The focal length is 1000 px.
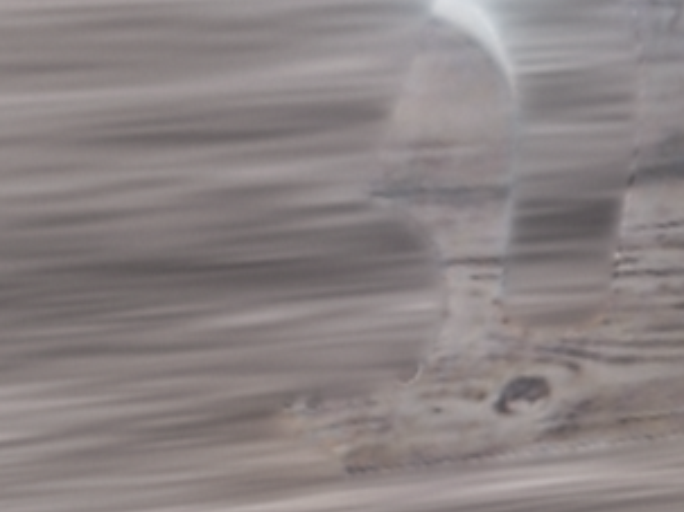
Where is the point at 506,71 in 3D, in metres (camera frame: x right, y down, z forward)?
(0.031, -0.035, 0.197)

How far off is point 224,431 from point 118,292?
43 mm

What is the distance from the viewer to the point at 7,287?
7.61 inches

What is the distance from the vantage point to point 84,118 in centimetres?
18.2

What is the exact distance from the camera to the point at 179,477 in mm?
223

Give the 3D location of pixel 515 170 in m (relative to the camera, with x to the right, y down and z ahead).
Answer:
(0.035, -0.017, 0.207)

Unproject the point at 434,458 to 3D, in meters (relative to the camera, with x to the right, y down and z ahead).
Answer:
(0.022, 0.048, 0.237)

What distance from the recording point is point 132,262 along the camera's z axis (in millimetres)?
197

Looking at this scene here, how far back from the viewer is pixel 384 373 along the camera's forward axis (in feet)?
0.73

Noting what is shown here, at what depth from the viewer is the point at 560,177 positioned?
0.688 ft

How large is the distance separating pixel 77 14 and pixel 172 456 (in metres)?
0.10

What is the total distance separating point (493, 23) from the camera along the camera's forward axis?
0.19 meters

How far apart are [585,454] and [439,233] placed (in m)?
0.07

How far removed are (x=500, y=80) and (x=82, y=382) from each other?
104mm

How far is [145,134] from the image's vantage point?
7.32 inches

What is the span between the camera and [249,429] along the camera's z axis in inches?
8.73

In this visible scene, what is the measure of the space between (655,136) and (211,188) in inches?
3.57
